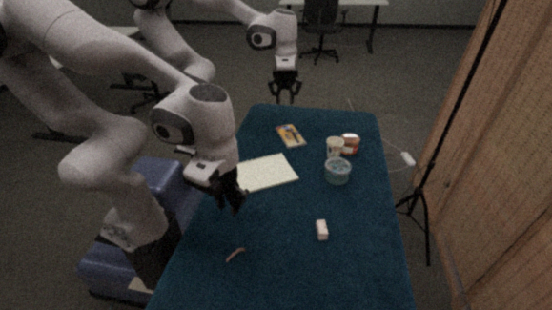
The distance separating the yellow razor package at (289, 132) and the white paper cup at (335, 144) is roughly 26.1 centimetres.
In this image, the depth of the notebook at (259, 177) is roughly 110.1 centimetres.
The light stand at (419, 189) appears at a camera distance of 153.6 centimetres.
From the notebook at (259, 177) to the light stand at (419, 189) it is 97.6 centimetres.
The distance from the camera to point (459, 208) is 145.9 centimetres.
The z-distance from the camera to the clear round tub at (331, 177) is 106.4 centimetres.
Between point (487, 204) and point (456, 120), the greater distance from the camera belongs to point (456, 120).
